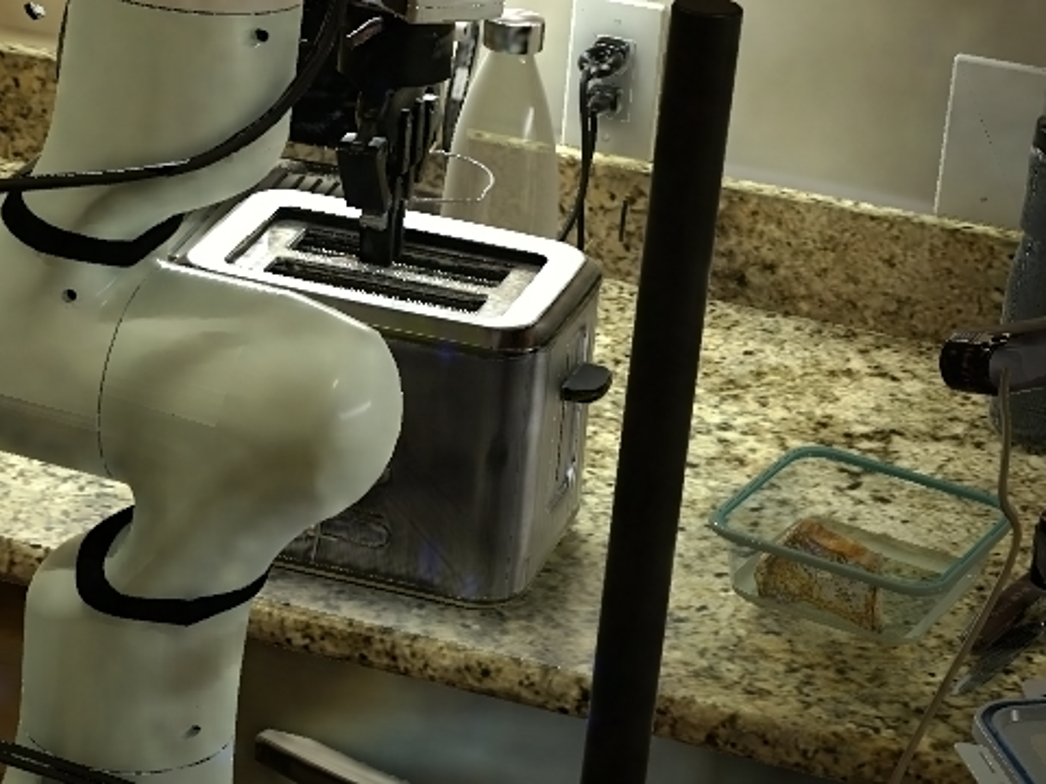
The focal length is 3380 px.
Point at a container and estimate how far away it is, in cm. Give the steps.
Pixel: (896, 608)
Edges: (721, 504), (975, 580)
Size in the image = sqrt((975 - 721)^2 + (580 - 504)^2) = 265 px
Actual size ≈ 17.2 cm
Depth = focal length * actual size / size in the image = 3380 * 17.2 / 265 = 219.4 cm
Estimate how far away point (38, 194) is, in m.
1.607
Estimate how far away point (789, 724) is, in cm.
205.7
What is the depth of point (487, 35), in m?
2.395
